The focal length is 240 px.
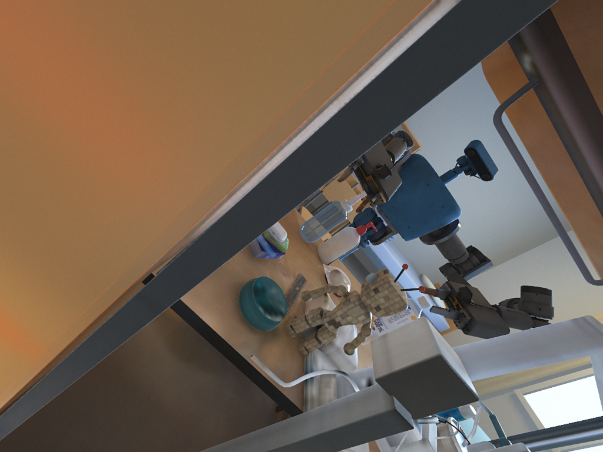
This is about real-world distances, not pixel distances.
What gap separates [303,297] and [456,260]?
2.953ft

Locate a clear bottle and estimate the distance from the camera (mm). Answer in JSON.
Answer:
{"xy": [308, 228], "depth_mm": 729}

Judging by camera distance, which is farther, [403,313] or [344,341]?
[403,313]

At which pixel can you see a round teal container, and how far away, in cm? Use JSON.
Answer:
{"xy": [242, 302], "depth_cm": 37.8}

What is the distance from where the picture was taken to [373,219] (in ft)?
3.35

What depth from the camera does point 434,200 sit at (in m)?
0.90

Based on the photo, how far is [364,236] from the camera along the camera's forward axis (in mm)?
1050

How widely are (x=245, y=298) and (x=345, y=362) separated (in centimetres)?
24.0

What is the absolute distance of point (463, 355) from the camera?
33.8cm

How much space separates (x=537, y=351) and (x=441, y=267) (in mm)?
862

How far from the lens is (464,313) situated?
1.791 feet

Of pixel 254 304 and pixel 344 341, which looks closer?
pixel 254 304

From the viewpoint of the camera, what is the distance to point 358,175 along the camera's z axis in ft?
1.78

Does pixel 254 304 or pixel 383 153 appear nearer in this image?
pixel 254 304

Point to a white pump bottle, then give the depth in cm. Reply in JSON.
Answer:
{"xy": [340, 242], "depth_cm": 73.9}

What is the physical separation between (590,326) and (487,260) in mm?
834

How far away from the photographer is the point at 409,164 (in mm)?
906

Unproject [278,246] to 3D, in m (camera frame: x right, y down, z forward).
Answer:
(-0.050, 0.045, 0.533)

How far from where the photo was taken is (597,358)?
1.051 feet

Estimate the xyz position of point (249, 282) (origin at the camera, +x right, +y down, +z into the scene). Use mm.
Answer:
(-87, 94, 402)
